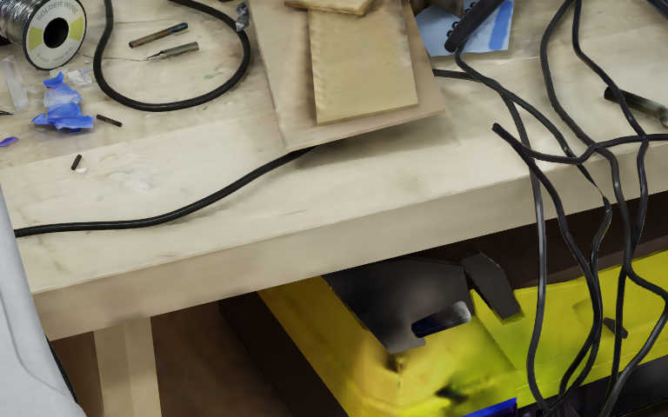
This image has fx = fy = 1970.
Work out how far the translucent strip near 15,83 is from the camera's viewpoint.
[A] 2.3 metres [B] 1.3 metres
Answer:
B
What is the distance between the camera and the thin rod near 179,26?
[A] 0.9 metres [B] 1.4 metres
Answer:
B
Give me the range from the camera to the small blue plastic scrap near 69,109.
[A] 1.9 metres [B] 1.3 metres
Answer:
B
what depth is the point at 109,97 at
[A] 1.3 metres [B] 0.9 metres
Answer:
A
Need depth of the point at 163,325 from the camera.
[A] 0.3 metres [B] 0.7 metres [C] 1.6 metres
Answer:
C
